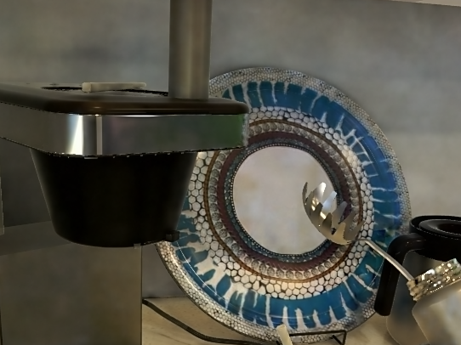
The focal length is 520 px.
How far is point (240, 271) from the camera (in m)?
0.742
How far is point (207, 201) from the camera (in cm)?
75.3
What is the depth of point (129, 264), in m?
0.578
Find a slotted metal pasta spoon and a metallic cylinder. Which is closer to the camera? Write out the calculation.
Slotted metal pasta spoon: pixel (313, 203), depth ≈ 62.3 cm
Metallic cylinder: pixel (190, 42), depth ≈ 37.3 cm
Comparison: 37.3 < 62.3
Answer: metallic cylinder
